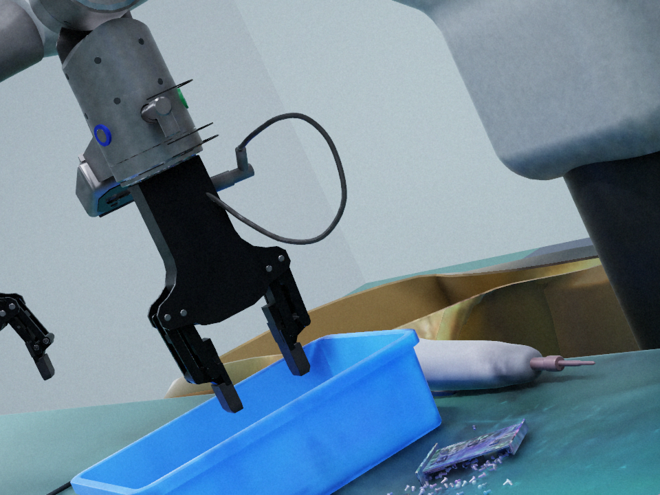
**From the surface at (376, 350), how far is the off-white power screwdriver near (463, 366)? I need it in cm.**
The 3D distance between the surface at (376, 350) and the off-white power screwdriver near (463, 366) comes to 6.3 centimetres.

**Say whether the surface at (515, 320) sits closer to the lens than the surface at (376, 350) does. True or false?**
False.

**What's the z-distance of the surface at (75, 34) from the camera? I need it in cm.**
The distance between the lens and the surface at (75, 34) is 86.4 centimetres.

